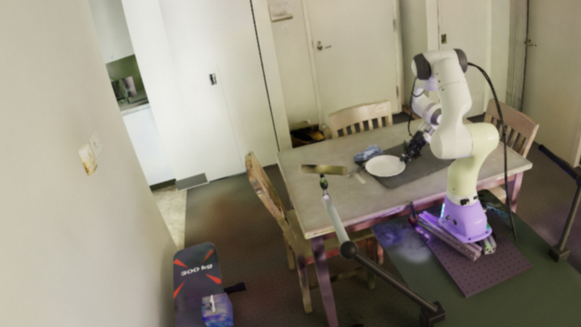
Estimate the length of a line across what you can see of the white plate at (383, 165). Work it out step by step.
Real span ≈ 19.7 cm
Opposite edges: (365, 165), (405, 165)
Span in the image = 405 - 365 = 40 px
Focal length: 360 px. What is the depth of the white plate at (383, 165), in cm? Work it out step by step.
Distance from the camera = focal length * real span / span in the image = 360 * 19.7 / 40 = 177.3 cm
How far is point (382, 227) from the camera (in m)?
1.473
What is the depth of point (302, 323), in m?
1.945
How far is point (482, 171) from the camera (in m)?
1.678
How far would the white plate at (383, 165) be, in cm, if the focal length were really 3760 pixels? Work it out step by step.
Distance from the camera = focal length * real span / span in the image = 3760 * 19.7 / 40 = 1851.8 cm
